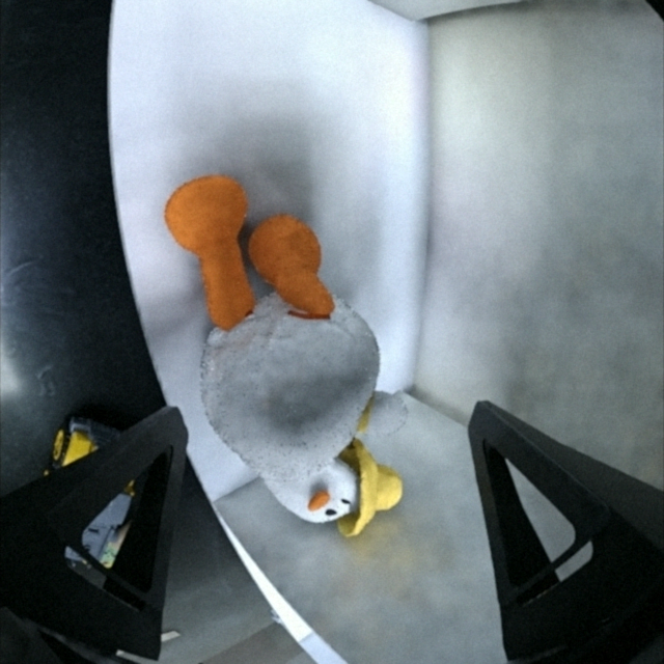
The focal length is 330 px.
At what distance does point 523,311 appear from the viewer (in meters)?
0.20

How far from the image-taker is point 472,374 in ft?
0.81

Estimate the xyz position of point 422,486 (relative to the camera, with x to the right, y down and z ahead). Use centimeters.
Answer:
(5.9, 10.0, 19.6)

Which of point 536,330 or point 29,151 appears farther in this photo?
point 536,330

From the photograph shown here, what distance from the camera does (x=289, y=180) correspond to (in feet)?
0.49

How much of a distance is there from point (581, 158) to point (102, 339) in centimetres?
32.1

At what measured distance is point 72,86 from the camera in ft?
0.38

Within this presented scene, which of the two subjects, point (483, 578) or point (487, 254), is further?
point (487, 254)

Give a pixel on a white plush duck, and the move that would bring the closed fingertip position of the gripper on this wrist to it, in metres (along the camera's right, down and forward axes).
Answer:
[280,387], offset (-0.015, -0.010, 0.008)

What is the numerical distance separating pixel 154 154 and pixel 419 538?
229mm

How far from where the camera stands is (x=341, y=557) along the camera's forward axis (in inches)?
6.06

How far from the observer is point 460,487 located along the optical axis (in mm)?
192

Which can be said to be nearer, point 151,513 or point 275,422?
point 151,513

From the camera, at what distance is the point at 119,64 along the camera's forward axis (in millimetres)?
78

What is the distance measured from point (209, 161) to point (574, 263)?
0.663 ft

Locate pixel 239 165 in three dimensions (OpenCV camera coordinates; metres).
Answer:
(-0.040, -0.072, 0.129)

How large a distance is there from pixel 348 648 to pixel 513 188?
0.886 ft

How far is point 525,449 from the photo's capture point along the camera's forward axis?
66 millimetres
